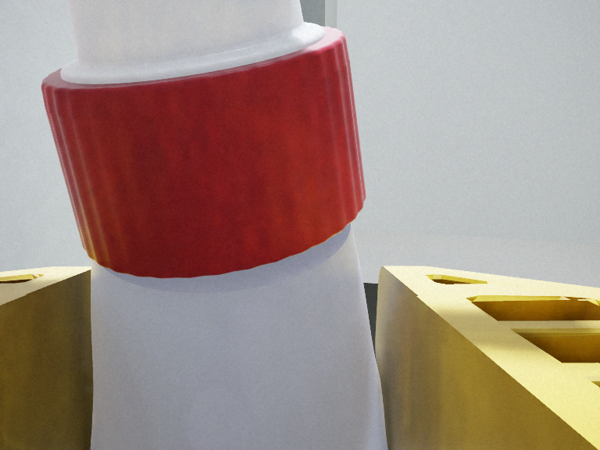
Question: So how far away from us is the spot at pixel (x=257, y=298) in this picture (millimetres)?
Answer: Looks like 61 mm.

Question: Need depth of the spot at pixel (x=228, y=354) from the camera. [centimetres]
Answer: Maybe 6.2 cm.

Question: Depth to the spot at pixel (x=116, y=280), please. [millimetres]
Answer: It's about 63 mm away.

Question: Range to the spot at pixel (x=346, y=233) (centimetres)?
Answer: The depth is 6.9 cm.

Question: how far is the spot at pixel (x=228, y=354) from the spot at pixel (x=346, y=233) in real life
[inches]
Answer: approx 0.7 in

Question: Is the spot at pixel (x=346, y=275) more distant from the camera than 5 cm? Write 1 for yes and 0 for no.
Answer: 1

